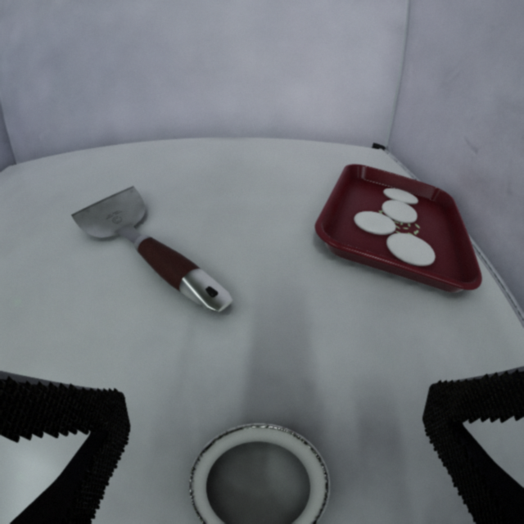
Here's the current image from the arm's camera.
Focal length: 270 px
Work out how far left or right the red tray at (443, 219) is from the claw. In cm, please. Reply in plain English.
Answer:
The TCP must translate sideways to align with the red tray at (443, 219), by 24.9 cm to the right.
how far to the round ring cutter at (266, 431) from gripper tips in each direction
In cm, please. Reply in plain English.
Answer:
To land the fingertips on the round ring cutter at (266, 431), translate the gripper 0.4 cm to the left, 3.1 cm down and 4.6 cm forward.
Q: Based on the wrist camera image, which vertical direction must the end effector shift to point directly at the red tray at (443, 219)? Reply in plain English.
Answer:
In this camera frame, the fingers aim at the red tray at (443, 219) once they move up.
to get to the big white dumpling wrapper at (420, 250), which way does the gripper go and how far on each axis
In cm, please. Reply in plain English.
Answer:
I can touch the big white dumpling wrapper at (420, 250) with my fingertips by moving 16.3 cm to the right, 7.2 cm up and 18.3 cm forward.
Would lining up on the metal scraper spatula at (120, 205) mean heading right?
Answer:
No.
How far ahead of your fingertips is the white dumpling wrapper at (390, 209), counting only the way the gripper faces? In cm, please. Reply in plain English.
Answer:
Projected onto the approach axis, the distance from the fingertips to the white dumpling wrapper at (390, 209) comes to 24.2 cm.
